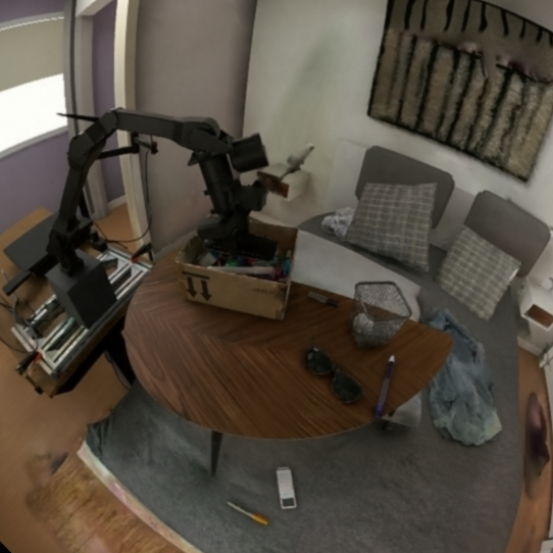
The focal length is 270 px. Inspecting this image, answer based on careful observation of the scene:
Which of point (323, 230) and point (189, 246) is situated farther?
point (323, 230)

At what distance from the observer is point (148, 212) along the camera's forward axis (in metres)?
1.790

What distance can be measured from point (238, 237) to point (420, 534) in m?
1.075

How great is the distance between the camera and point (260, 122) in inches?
82.35

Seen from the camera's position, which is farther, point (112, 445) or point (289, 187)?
point (289, 187)

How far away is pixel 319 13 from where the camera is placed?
4.253ft

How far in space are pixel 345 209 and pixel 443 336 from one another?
1.437m

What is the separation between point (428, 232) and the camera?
1292mm

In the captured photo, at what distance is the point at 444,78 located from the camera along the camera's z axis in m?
1.168

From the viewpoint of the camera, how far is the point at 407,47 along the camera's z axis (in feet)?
3.826

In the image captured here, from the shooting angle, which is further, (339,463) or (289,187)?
(289,187)

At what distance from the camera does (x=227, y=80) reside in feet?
5.686

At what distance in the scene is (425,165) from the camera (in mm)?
1422

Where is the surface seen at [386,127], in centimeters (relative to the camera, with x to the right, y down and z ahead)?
(75.3, -102.9, 159.2)

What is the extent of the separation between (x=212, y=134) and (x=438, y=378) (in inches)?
45.17

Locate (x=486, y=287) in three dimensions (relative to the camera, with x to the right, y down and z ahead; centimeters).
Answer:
(118.7, 7.4, 124.0)

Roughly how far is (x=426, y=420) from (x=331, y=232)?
3.977 feet
